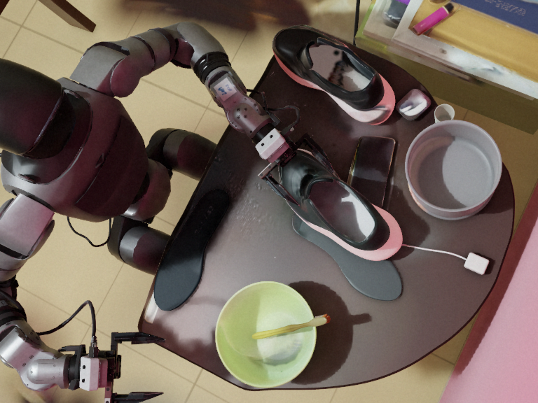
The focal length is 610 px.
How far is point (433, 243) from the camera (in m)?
1.186
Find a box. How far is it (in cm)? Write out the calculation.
Location: (506, 44)
Edges: (494, 63), (508, 28)
Size in the image = √((508 − 494)² + (63 − 28)²) = 38 px
Physical size ≈ 9.6 cm
Distance from the camera = focal length × physical size / size in the image = 610 × 9.6 / 38 = 154.1 cm
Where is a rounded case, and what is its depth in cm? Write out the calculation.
Location: (418, 103)
Edges: (402, 115), (424, 93)
Size in the image = √((424 − 402)² + (115 − 93)²) = 31 px
Physical size ≈ 6.2 cm
Distance from the camera = focal length × physical size / size in the image = 610 × 6.2 / 31 = 122.0 cm
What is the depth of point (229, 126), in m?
1.294
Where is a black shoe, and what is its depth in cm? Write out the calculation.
Location: (363, 103)
Edges: (275, 34), (393, 109)
Size in the image = √((393 − 275)² + (109 − 34)²) = 140 px
Physical size ≈ 29.0 cm
Distance from the camera = focal length × physical size / size in the image = 610 × 29.0 / 140 = 126.4 cm
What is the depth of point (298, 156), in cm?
118.4
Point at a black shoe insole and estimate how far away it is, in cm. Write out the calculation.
Location: (190, 242)
Edges: (161, 309), (221, 189)
Size in the image = √((221 − 161)² + (309 − 189)²) = 134 px
Physical size ≈ 26.8 cm
Distance from the camera = focal length × physical size / size in the image = 610 × 26.8 / 134 = 122.0 cm
